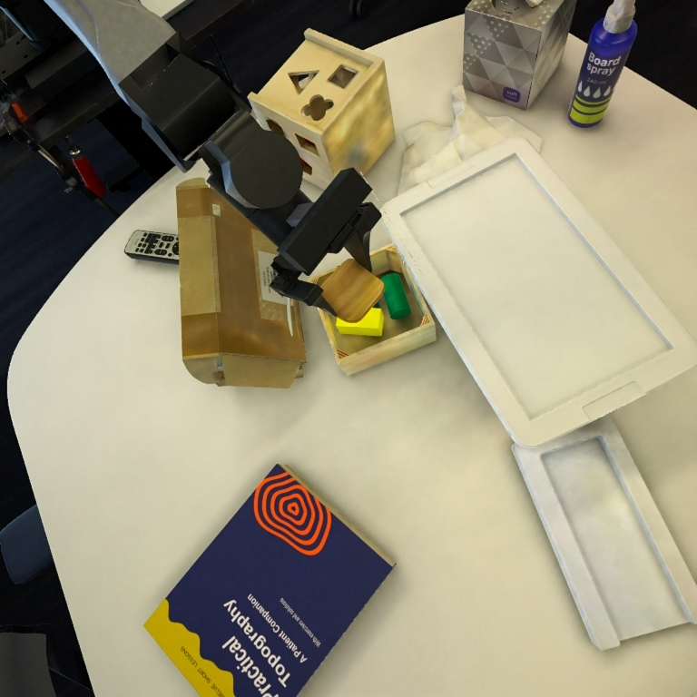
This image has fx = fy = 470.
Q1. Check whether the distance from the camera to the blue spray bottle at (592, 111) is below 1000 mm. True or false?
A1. true

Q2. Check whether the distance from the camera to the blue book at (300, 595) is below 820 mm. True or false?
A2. true

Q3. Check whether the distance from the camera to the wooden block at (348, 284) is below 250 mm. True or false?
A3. false

